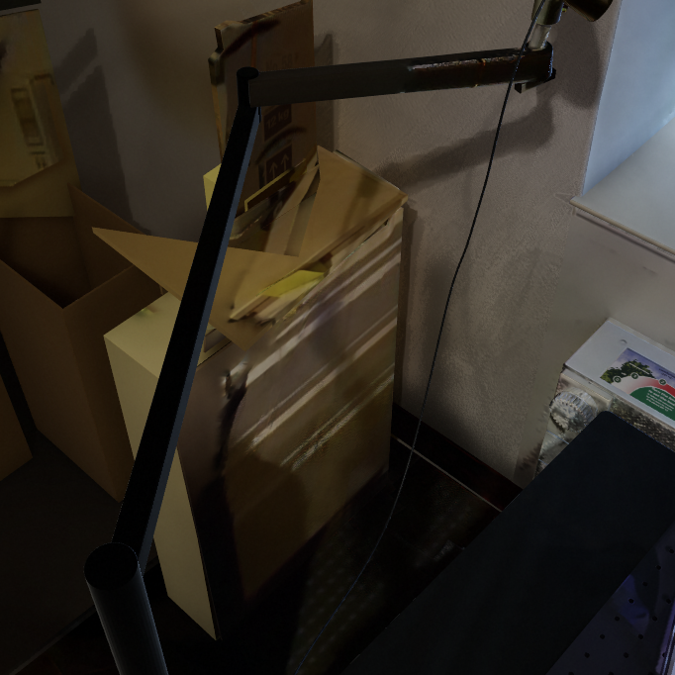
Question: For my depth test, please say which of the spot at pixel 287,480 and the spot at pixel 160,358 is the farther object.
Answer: The spot at pixel 287,480

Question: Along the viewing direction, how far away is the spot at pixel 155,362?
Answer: Approx. 115.8 centimetres

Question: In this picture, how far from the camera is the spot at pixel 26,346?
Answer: Approx. 168.0 centimetres

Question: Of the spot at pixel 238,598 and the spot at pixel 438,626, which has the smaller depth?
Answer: The spot at pixel 438,626

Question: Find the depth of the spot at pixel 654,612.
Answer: Approx. 86.3 centimetres

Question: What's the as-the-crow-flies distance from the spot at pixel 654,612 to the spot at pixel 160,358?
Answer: Approx. 64.4 centimetres

